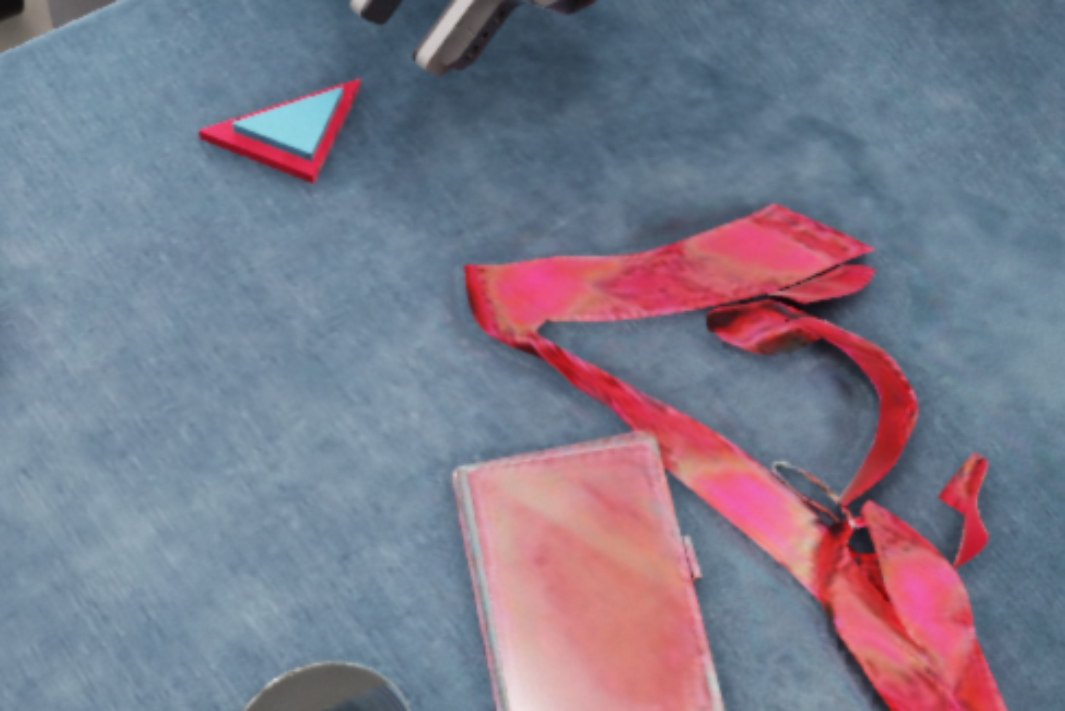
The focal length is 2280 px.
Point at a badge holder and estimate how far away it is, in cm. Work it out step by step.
Location: (569, 572)
Edge pixels: (479, 629), (692, 588)
Size in the image = √((692 − 479)² + (629 − 588)²) = 217 px
Real size ≈ 8.2 cm
Depth = focal length × real size ÷ size in the image = 2280 × 8.2 ÷ 217 = 86.2 cm
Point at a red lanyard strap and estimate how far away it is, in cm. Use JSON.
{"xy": [930, 618], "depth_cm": 85.9}
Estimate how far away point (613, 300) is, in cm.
91.0
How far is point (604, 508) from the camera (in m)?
0.87
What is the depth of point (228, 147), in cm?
90.7
